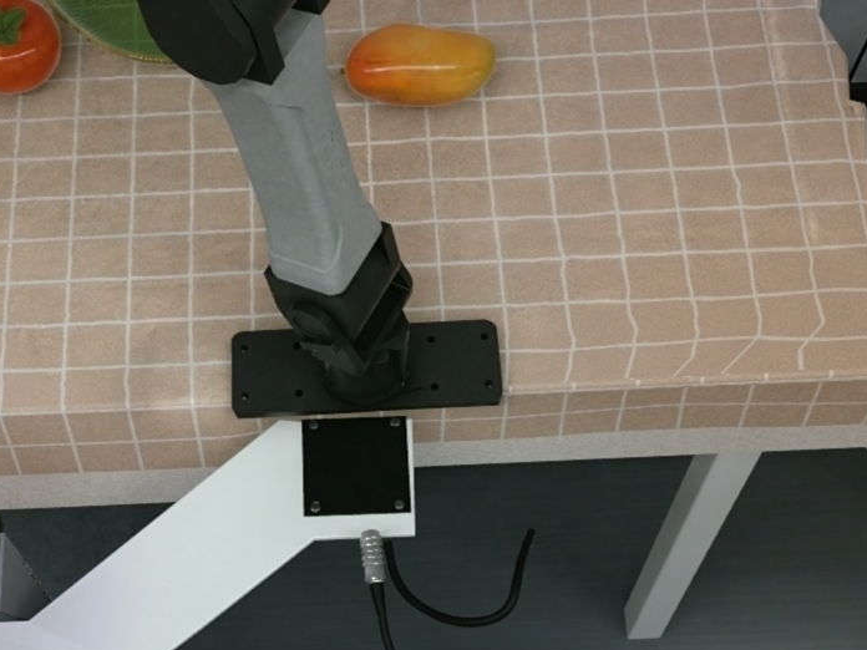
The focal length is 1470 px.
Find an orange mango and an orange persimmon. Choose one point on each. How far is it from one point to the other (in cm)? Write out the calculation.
Orange mango: pixel (425, 64), depth ~ 114.6 cm
Orange persimmon: pixel (6, 50), depth ~ 116.8 cm
Difference across the image ~ 33.1 cm
Depth difference = 116.8 - 114.6 = 2.2 cm
Distance = sqrt(difference across the image**2 + depth difference**2) = sqrt(33.1**2 + 2.2**2) = 33.2 cm
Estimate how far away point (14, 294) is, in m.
1.141
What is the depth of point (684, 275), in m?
1.121
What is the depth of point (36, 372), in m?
1.111
